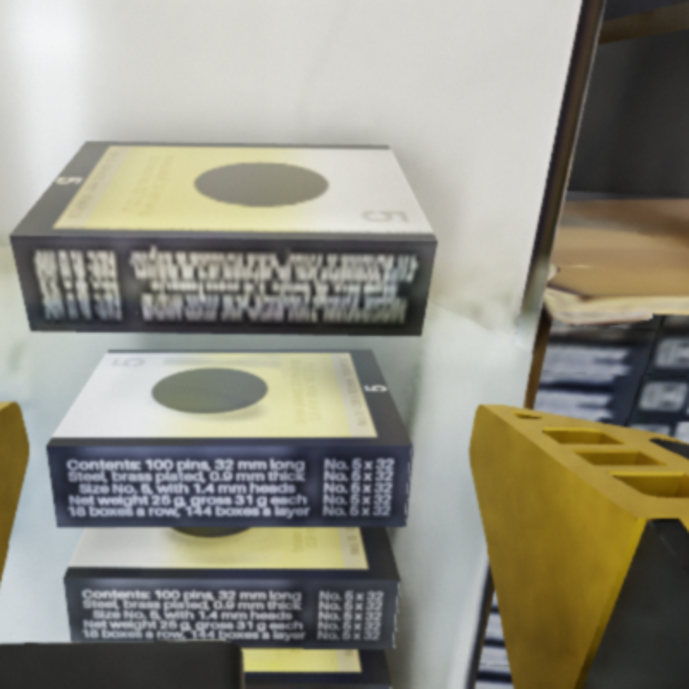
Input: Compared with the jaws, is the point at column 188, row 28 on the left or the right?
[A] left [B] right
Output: A
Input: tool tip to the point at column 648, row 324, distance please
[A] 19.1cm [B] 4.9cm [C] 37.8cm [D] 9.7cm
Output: A
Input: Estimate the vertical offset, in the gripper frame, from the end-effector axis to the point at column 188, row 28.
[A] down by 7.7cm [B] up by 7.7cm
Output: B
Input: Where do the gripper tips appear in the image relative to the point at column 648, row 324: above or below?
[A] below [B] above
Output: A
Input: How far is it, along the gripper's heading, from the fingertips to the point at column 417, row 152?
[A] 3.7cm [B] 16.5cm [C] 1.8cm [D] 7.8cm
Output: A
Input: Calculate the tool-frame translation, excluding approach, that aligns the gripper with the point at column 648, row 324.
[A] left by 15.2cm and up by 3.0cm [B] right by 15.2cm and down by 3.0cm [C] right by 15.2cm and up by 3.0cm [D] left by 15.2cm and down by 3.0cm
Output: B
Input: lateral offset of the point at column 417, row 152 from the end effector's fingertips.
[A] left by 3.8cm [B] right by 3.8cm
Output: B
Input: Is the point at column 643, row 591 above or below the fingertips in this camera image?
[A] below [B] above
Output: A
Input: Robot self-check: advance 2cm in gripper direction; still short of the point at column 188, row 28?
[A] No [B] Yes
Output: B
